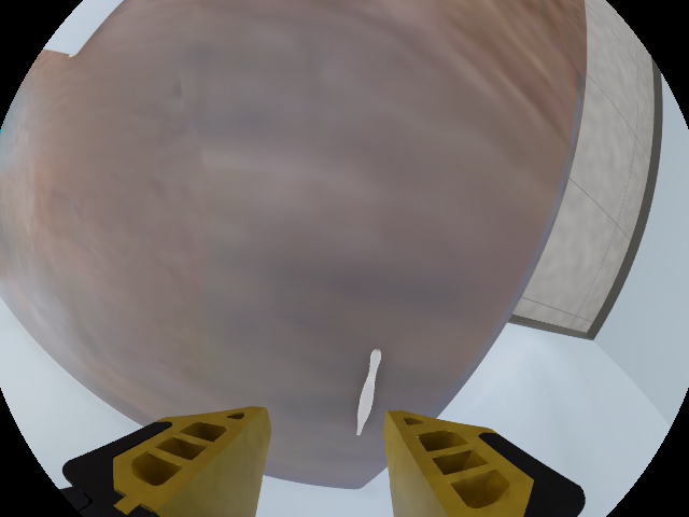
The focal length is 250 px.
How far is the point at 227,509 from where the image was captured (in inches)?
1.44

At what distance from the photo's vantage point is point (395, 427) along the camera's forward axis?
63 mm

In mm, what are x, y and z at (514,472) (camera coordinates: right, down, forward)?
(34, 43, 30)

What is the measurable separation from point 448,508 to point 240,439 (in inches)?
2.16

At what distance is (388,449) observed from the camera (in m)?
0.069

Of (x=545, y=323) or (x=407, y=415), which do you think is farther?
(x=545, y=323)

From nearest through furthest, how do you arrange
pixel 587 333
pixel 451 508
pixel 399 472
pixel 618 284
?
pixel 451 508, pixel 399 472, pixel 618 284, pixel 587 333

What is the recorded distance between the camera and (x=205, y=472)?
1.35 inches

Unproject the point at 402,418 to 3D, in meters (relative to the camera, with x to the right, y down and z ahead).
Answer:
(0.018, 0.050, 0.067)

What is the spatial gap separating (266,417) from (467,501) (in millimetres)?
70

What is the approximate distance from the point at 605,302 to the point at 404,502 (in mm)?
1941

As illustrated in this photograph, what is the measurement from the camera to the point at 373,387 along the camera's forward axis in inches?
5.88

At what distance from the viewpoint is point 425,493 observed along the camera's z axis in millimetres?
34

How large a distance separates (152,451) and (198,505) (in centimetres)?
1.6

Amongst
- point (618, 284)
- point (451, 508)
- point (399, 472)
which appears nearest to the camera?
point (451, 508)

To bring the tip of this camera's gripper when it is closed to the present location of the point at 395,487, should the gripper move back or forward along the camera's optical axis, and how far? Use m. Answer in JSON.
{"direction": "back", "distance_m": 0.024}

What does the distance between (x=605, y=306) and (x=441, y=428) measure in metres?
1.919

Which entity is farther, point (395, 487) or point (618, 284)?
point (618, 284)

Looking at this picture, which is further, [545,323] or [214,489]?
[545,323]

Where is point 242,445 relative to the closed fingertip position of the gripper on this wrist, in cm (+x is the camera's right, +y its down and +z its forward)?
(-2.2, -0.6, -2.4)

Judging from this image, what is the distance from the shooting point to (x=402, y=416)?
6.9 cm

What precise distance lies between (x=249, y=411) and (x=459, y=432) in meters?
0.065

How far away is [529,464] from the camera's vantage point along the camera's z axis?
3.0 cm

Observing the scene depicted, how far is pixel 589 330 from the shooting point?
3.519ft

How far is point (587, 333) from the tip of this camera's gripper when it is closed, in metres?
1.956

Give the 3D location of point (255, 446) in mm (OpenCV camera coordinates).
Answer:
(-29, 60, 62)

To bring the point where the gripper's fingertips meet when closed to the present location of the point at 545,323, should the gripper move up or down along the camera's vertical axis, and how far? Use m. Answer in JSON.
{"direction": "down", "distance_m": 0.287}
